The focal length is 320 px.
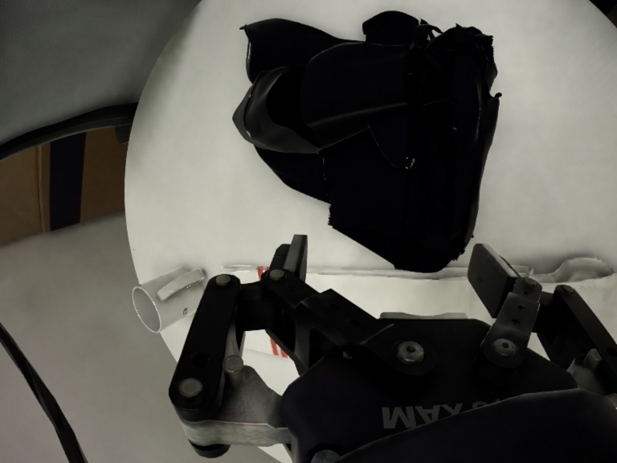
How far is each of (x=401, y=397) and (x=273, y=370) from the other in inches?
17.85

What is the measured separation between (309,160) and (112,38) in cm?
36.2

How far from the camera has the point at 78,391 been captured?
2.185 ft

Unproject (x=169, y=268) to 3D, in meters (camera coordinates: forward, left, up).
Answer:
(0.544, 0.257, -0.069)

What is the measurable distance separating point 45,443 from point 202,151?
2.821ft

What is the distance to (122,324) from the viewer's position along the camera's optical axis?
92.7 cm

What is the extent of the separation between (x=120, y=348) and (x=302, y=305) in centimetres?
103.7

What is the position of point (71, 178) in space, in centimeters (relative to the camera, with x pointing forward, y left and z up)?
(101.0, 94.8, 21.0)

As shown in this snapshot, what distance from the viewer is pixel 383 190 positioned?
24.7 centimetres

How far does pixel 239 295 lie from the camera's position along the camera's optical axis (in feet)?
0.338

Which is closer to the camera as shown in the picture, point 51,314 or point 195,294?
point 195,294

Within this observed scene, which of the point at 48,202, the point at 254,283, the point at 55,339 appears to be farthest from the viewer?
the point at 48,202

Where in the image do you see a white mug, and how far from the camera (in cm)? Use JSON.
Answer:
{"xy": [184, 298], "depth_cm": 46.6}

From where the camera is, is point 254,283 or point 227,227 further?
point 227,227

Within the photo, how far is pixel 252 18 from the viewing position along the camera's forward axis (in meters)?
0.330

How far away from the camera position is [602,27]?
0.154 meters

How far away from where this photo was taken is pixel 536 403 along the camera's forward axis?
0.032m

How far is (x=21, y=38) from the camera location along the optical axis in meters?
0.195
